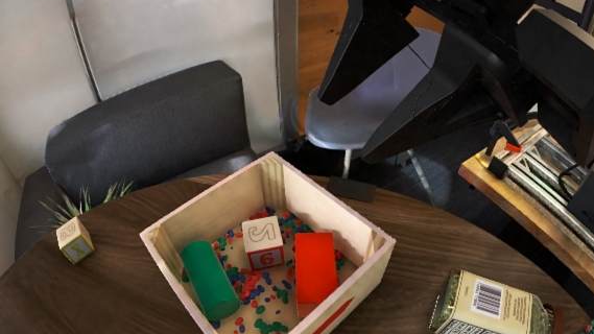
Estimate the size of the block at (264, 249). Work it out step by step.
Physical size ~ 4.1 cm
Endpoints: (258, 219), (268, 268)
Size in the image = sqrt((268 - 258)**2 + (268 - 219)**2) = 50 px
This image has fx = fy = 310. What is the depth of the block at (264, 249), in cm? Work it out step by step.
Distance = focal length * physical size / size in the image = 310 * 4.1 / 50 = 25.4 cm
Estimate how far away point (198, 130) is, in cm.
119.5
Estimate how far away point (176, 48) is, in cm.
118.8
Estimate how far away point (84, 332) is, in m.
0.187
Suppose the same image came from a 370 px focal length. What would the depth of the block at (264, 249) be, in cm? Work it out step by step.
Distance = focal length * physical size / size in the image = 370 * 4.1 / 50 = 30.3 cm
